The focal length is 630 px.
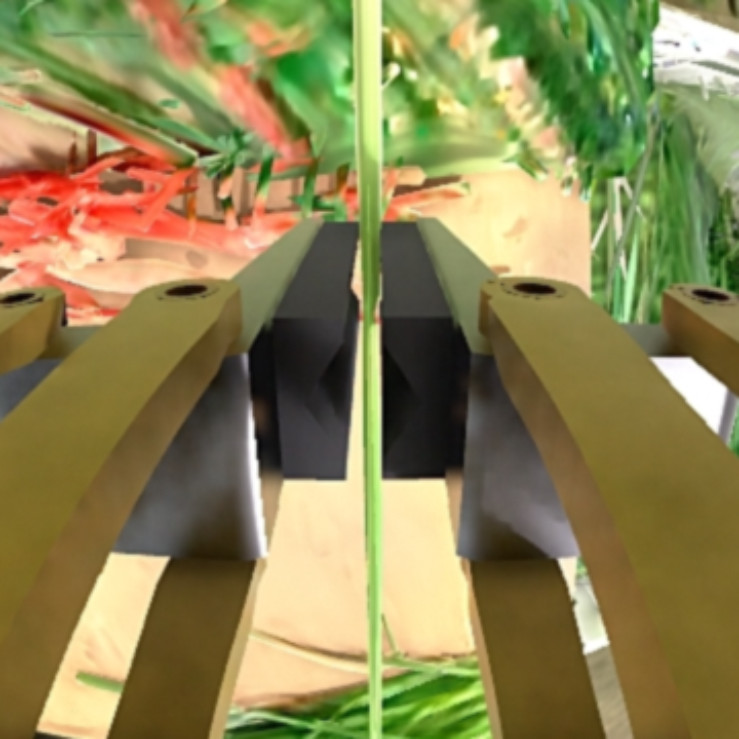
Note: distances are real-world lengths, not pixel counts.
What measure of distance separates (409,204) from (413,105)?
5.6 cm

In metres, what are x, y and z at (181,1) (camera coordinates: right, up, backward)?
(-0.063, 0.126, -0.183)

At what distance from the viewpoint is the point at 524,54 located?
0.815 feet

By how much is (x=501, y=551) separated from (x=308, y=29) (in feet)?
0.666

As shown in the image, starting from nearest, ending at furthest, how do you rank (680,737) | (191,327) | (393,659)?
1. (680,737)
2. (191,327)
3. (393,659)

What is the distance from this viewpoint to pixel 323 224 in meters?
0.124

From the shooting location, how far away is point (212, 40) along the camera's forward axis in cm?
19.9

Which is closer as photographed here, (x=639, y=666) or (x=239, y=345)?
(x=639, y=666)

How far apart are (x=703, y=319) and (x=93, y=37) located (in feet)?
0.765

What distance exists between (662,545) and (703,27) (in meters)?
0.560

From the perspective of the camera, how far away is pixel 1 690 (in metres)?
0.016

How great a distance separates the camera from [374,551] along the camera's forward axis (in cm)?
14.1

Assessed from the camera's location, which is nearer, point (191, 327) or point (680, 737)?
point (680, 737)

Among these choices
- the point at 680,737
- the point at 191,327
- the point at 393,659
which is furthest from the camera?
the point at 393,659

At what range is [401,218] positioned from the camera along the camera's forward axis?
29.3 centimetres

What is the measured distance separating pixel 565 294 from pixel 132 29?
21.0cm

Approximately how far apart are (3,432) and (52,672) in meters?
0.015

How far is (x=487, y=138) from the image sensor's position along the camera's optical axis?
0.941 feet

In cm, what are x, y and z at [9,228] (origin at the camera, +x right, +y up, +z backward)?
(-15.5, 6.1, -23.6)

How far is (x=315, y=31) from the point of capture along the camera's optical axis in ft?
0.672

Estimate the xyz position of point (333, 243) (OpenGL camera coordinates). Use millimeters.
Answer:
(-6, 21, -105)

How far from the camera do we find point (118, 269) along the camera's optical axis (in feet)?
0.868
